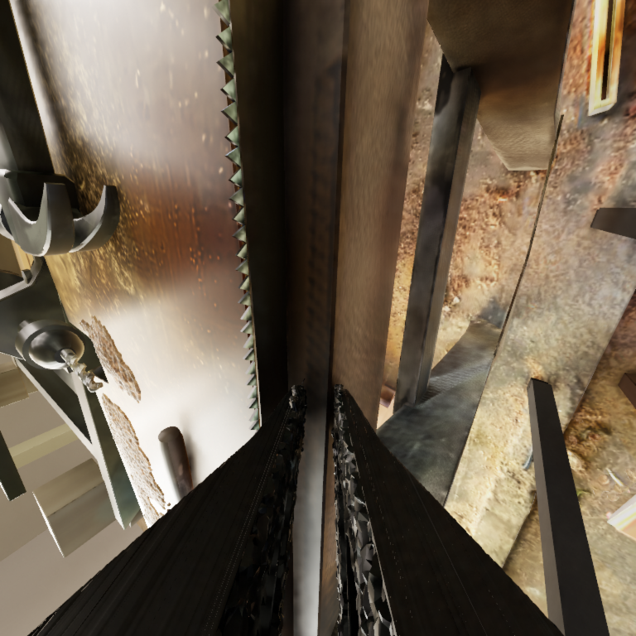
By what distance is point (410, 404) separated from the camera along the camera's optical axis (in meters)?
0.394

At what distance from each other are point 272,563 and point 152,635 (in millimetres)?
50

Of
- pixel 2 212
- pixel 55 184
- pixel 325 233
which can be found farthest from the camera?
pixel 2 212

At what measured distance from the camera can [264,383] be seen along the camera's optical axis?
94 mm

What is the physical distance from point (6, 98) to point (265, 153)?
183 millimetres

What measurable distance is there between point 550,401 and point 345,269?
83.1 cm

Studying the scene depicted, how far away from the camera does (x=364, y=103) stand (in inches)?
2.93

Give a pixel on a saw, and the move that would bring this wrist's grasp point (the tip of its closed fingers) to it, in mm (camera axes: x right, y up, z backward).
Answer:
[254,60], offset (-16, 94, 32)

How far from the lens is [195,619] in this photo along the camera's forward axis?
2.8 cm

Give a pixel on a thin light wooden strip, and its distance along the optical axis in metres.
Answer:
[607, 69], 0.526 metres

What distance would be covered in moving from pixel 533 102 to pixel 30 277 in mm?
713

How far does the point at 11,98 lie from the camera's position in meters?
0.145

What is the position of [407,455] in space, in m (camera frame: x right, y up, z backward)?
(0.101, -0.156, -0.303)

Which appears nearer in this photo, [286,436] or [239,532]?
[239,532]

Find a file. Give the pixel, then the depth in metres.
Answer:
[176, 474], 0.215 metres

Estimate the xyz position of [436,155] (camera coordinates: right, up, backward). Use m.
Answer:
(0.136, 0.187, -0.306)

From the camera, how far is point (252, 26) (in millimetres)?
64

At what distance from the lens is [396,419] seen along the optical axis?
14.35 inches

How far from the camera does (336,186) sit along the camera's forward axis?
0.071m
